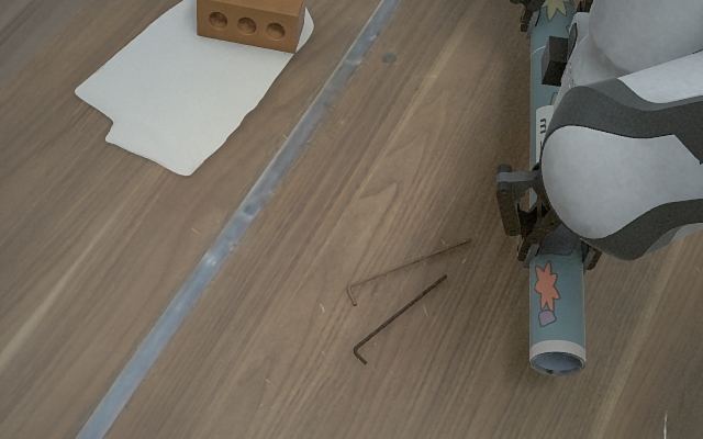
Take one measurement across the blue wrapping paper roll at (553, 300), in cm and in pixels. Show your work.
True span ≈ 4.2 cm
Edges: (529, 300), (584, 300)
Span in the image = 584 − 529 = 55 px
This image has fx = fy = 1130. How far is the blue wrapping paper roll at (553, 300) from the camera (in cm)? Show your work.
Depth = focal length × true span / span in the image = 1130 × 4.2 / 55 = 86.3 cm
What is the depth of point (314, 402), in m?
0.91
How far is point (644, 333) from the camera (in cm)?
98.0
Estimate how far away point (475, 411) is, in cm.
92.1
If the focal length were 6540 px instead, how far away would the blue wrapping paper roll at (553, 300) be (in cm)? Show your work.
Depth = focal length × true span / span in the image = 6540 × 4.2 / 55 = 499.4 cm
